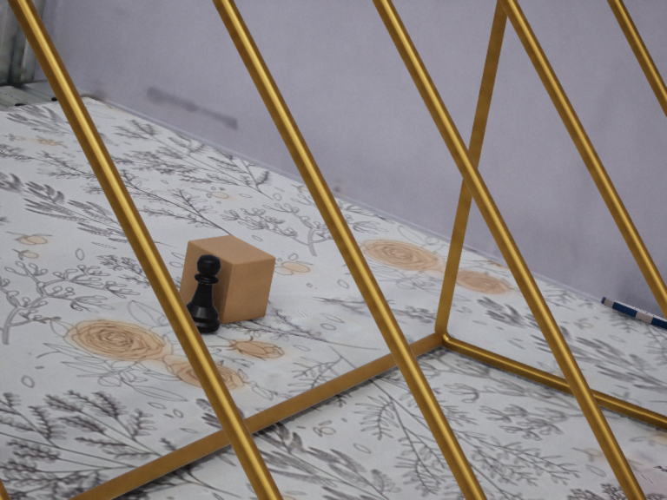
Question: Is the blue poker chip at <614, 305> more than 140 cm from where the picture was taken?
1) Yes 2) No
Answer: 2

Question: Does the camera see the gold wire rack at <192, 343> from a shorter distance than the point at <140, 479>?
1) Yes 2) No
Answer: 1

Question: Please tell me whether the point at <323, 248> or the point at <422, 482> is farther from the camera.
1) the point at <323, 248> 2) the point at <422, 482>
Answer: 1

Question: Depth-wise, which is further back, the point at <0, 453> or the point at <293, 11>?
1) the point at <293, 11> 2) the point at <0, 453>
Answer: 1

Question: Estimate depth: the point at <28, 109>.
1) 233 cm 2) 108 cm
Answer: 2

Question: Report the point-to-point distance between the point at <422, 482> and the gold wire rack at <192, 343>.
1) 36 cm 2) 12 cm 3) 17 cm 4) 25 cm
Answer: 4

